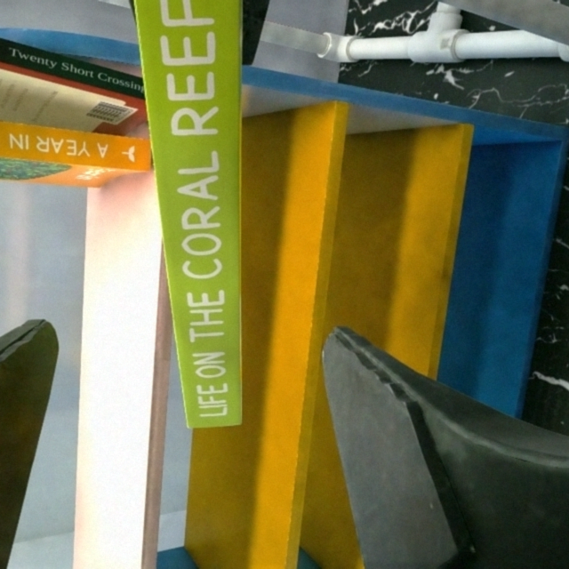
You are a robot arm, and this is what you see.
From the lens, the lime green book at pixel 205,38 is about 12 cm away.
From the lens, the surface at 168,86 is about 13 cm away.
From the lens, the orange book at pixel 108,158 is about 38 cm away.
From the lens, the surface at 142,325 is about 41 cm away.
From the lens, the surface at 231,117 is about 14 cm away.
Compared with the fingertips, the orange book at pixel 108,158 sits off to the side by 6 cm to the left.
For alignment with the surface at 231,117, the direction of travel is right.
The off-center distance of the surface at 142,325 from the gripper centerline is 4 cm to the left.
